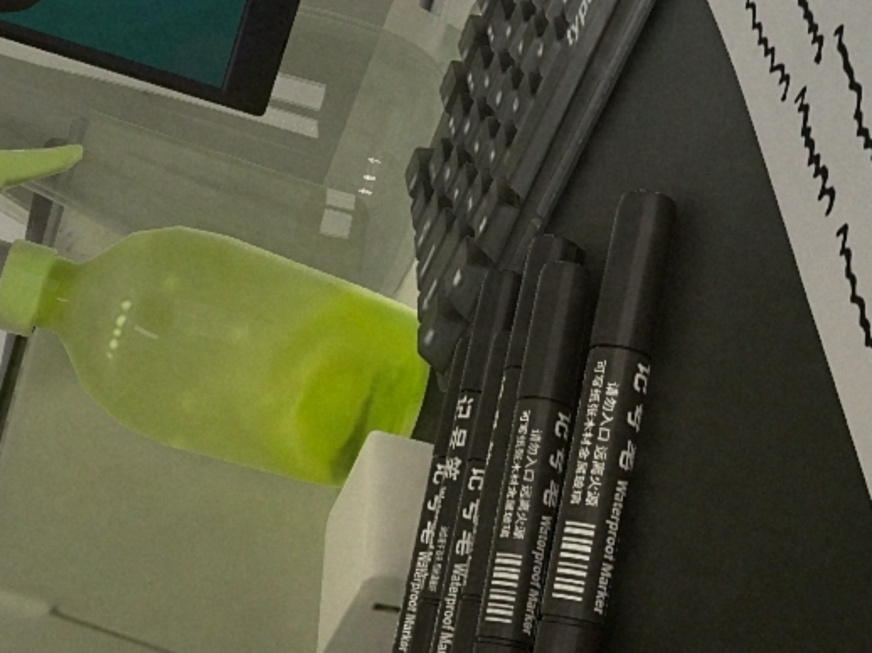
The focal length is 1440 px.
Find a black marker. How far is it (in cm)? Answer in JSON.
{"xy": [632, 271], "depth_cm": 34.2}
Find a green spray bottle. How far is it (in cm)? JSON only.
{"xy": [201, 349], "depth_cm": 51.3}
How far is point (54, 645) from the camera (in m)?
0.507
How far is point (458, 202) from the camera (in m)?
0.489
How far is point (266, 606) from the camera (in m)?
0.558
